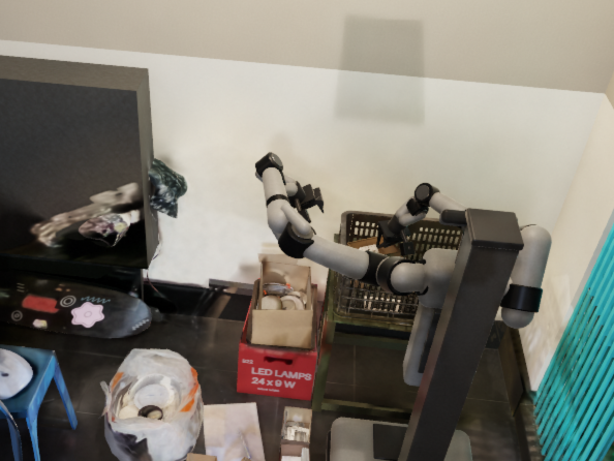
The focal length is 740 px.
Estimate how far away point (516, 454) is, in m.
2.71
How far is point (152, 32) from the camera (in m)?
2.41
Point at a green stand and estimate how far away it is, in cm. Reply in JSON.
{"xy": [327, 336], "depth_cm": 255.9}
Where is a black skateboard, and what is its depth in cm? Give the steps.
Position in the image: (133, 315)
Edge pixels: (50, 330), (58, 279)
Apparent span = sqrt((58 - 50)^2 + (330 - 279)^2) = 52 px
Real span ≈ 21.8 cm
Distance = focal length * real span / apparent span = 740 * 21.8 / 52 = 310.2 cm
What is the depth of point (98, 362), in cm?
296.5
